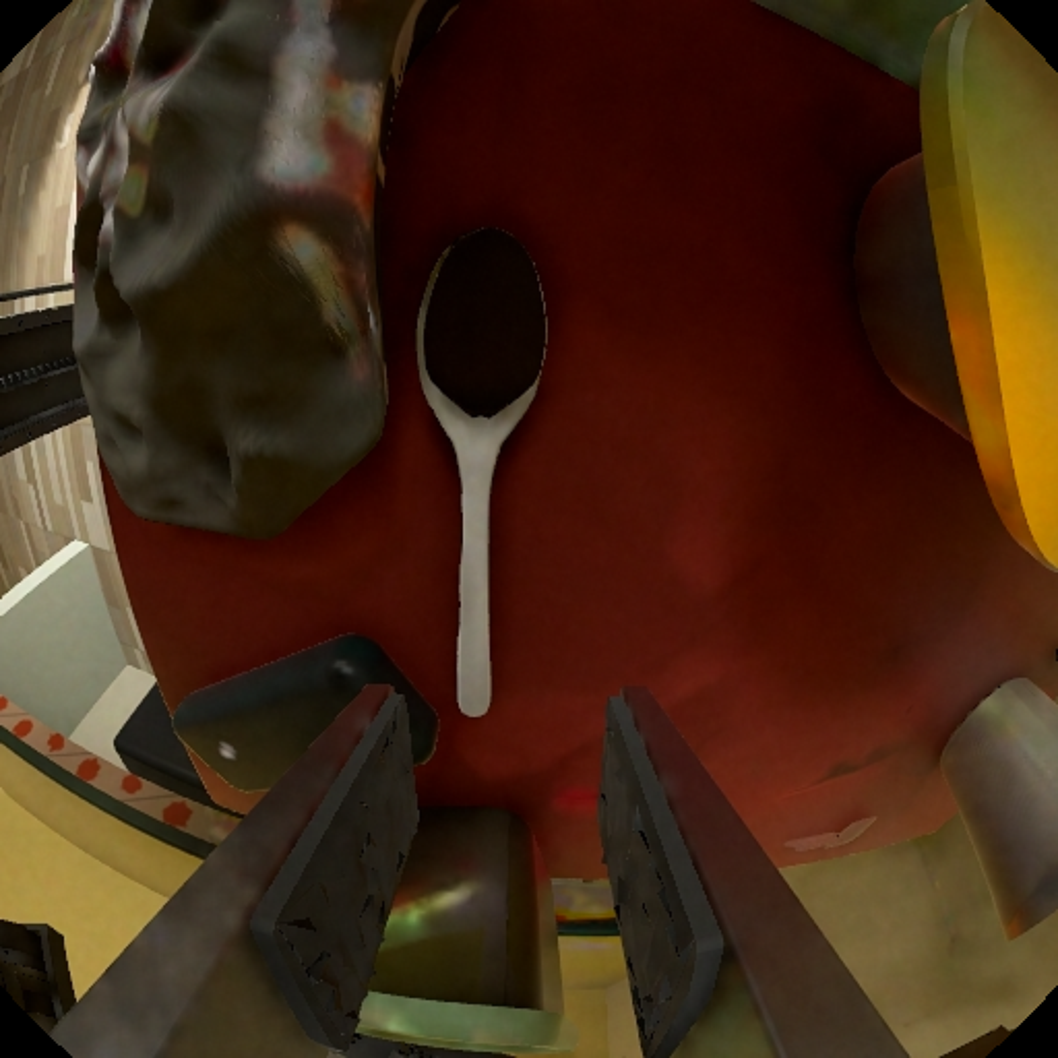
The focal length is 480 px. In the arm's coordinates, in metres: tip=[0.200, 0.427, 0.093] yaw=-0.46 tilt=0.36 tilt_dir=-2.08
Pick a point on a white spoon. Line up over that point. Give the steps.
White spoon: pixel (478, 350)
Going straight down, the gripper lands at: (522, 531)
Gap right in the picture ≈ -0.009 m
Gap up in the picture ≈ 0.051 m
Picture right, in the arm's axes = (cos(yaw), sin(yaw)) = (cos(-0.46), sin(-0.46)) = (0.896, -0.444)
Picture up, in the arm's axes = (-sin(yaw), cos(yaw)) = (0.444, 0.896)
Move = gap right · picture right + gap up · picture up = -0.009 · (0.896, -0.444) + 0.051 · (0.444, 0.896) = (0.015, 0.050) m
New position = tip + move = (0.200, 0.427) + (0.015, 0.050) = (0.215, 0.477) m
Distance to move = √(0.015² + 0.050²) = 0.052 m
Lined up already (within 0.02 m)? 0.052 ≥ 0.02, so no
